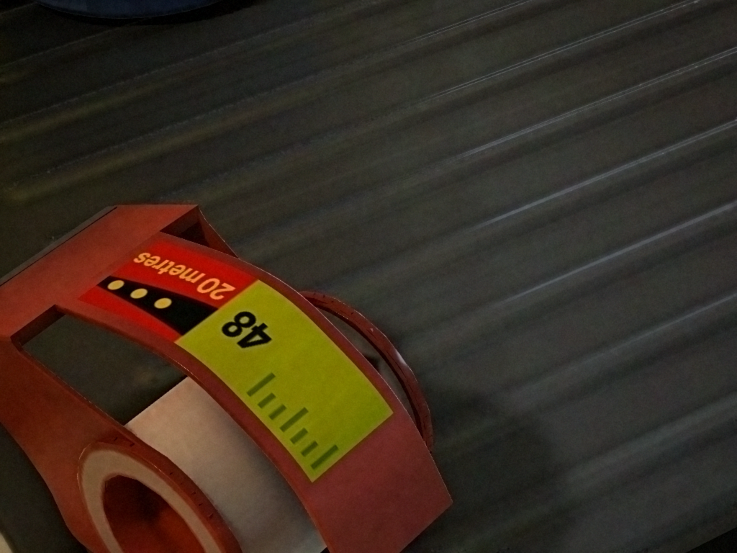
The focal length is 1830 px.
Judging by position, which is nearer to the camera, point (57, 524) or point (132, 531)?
point (132, 531)

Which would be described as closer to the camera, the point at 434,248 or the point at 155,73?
the point at 434,248

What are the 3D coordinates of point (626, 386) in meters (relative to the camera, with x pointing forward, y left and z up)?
(0.423, -0.060, -0.025)

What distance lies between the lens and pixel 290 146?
0.502 metres

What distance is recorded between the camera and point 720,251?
1.504 ft

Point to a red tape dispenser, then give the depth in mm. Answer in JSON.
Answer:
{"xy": [318, 394], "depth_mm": 349}

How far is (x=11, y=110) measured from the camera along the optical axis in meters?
0.523

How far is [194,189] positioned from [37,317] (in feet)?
0.418

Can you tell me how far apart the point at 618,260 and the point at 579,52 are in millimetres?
95

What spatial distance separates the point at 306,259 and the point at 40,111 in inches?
4.11

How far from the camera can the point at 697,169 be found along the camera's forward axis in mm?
485

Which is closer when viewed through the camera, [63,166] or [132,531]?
[132,531]

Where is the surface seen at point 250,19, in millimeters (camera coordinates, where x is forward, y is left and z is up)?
(554, 36, 78)

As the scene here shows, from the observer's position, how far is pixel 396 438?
35.4 centimetres

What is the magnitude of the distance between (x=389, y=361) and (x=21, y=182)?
163 millimetres

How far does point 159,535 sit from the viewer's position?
0.377 m

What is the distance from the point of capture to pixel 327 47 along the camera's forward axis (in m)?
0.540

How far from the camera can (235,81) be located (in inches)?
20.82
